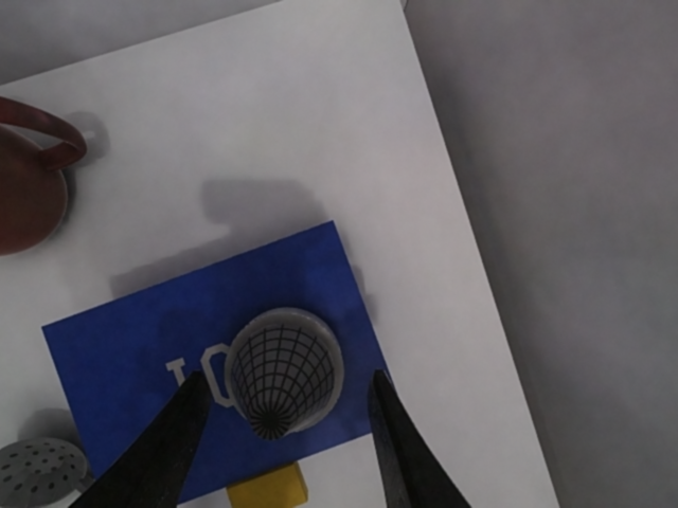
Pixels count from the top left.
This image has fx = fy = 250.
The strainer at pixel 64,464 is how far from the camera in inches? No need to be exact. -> 6 inches
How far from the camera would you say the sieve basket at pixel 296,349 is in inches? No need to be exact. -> 4 inches
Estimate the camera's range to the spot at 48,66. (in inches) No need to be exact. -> 7 inches
